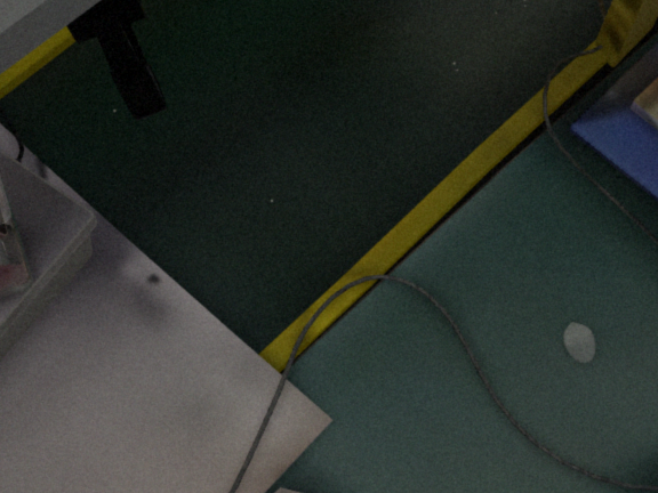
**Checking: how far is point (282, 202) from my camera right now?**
4.5 feet

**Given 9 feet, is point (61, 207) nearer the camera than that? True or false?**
true

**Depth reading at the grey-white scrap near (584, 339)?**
4.2 feet

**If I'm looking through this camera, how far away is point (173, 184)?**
4.5 feet

